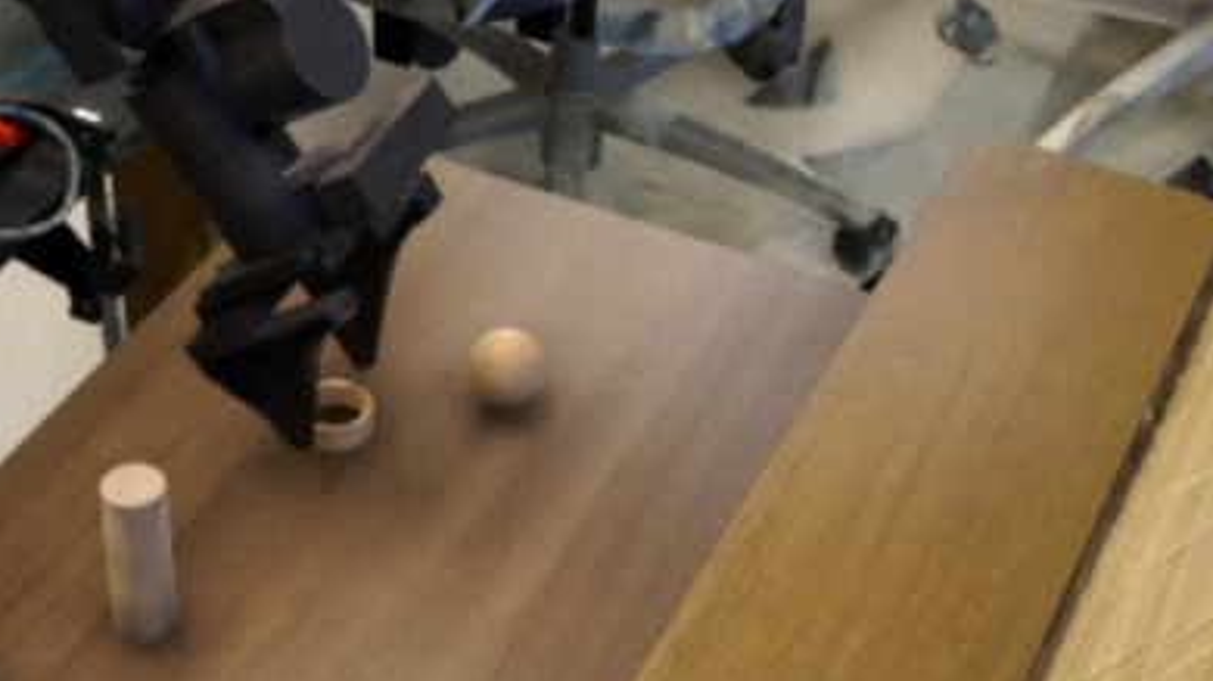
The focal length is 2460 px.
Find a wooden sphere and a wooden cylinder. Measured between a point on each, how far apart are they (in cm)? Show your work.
Wooden sphere: at (511, 368), depth: about 129.9 cm
Wooden cylinder: at (144, 561), depth: about 114.2 cm
Offset across the image: about 18.1 cm
Depth offset = 129.9 - 114.2 = 15.7 cm
Straight-line distance = sqrt(offset across the image^2 + depth offset^2) = sqrt(18.1^2 + 15.7^2) = 24.0 cm
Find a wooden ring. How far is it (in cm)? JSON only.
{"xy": [362, 424], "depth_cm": 128.7}
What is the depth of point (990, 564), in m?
1.071
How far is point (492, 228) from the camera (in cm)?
144.9
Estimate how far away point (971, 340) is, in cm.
118.9
